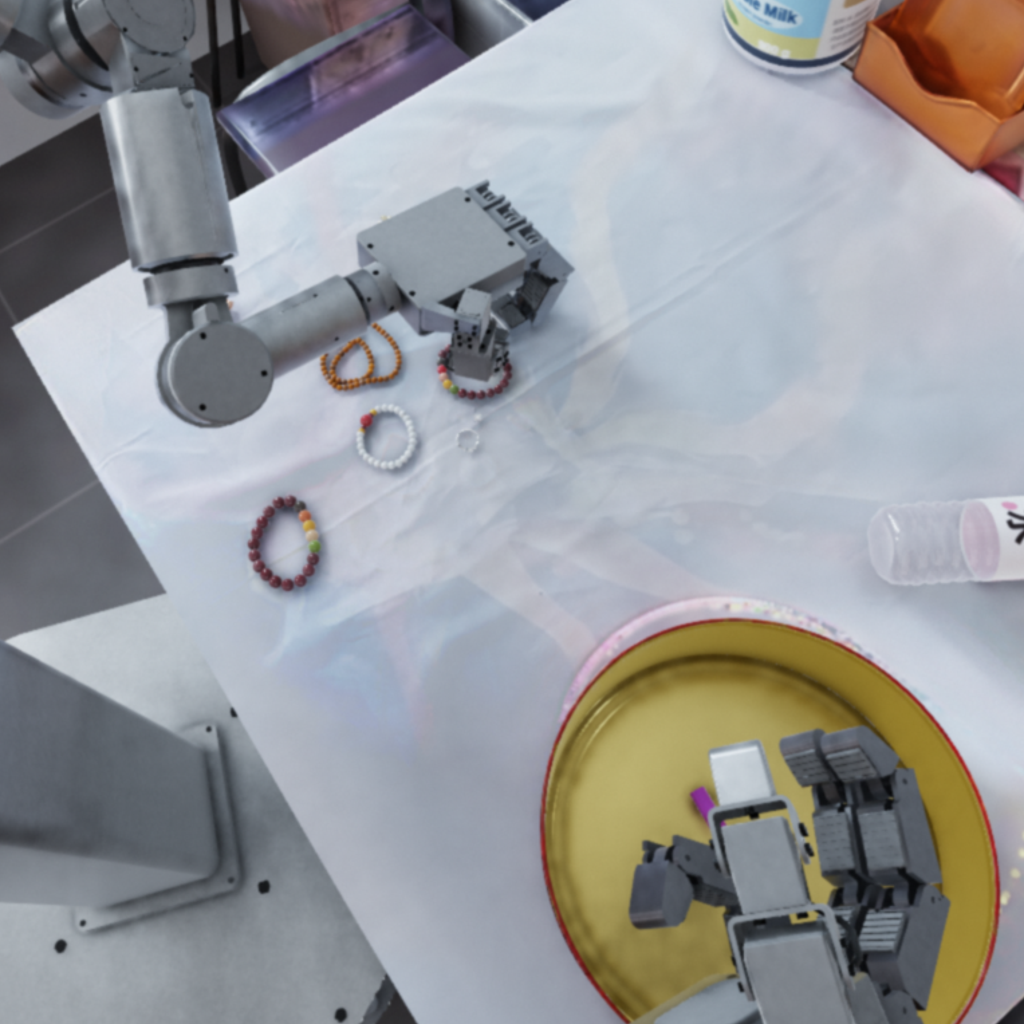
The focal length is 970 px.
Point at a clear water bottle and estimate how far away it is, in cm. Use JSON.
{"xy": [941, 542], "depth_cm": 69.4}
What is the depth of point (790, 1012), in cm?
34.3
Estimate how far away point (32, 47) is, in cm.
65.7
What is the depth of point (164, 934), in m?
1.005
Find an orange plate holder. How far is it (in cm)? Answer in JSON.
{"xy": [891, 74], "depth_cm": 92.4}
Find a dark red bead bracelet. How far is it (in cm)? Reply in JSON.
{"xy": [256, 555], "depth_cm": 79.5}
